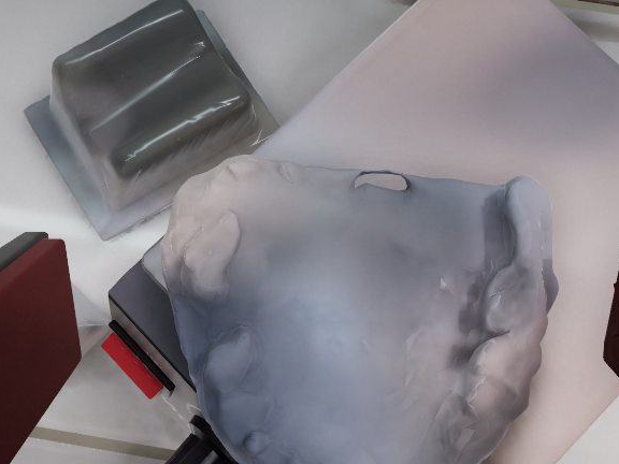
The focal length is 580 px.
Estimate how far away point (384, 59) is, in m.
0.125
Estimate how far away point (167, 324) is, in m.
0.122
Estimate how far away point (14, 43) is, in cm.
21.6
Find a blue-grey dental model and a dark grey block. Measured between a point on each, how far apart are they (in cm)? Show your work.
Blue-grey dental model: at (393, 309), depth: about 11.0 cm
Dark grey block: at (158, 75), depth: about 18.7 cm
Offset in the image plane: about 9.2 cm
Depth offset = 18.7 - 11.0 = 7.7 cm
Distance = sqrt(offset in the image plane^2 + depth offset^2) = sqrt(9.2^2 + 7.7^2) = 12.0 cm
